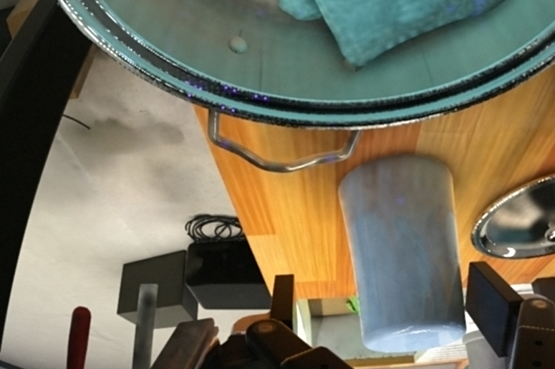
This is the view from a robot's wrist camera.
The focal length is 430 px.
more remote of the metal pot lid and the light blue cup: metal pot lid
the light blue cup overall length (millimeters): 74
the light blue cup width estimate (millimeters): 40
